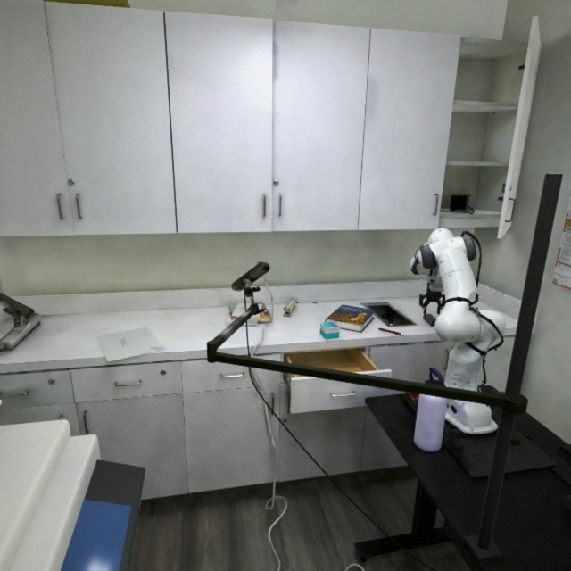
* **the cabinet door at 317,191 distance to camera:** 2.02 meters
* **the spot at pixel 212,60 compared to the spot at pixel 190,268, nearer:** the spot at pixel 212,60
* **lens-to-large envelope at 137,342 distance:** 1.90 meters
* **nearer item, the spot at pixel 304,130 vs the spot at pixel 451,464:** the spot at pixel 451,464
* **farther from viewpoint the spot at pixel 509,236 vs the spot at pixel 216,95:** the spot at pixel 509,236
* **the drawer at 145,384 z-depth:** 1.83 meters
* **distance from camera to the spot at pixel 102,228:** 1.88 meters
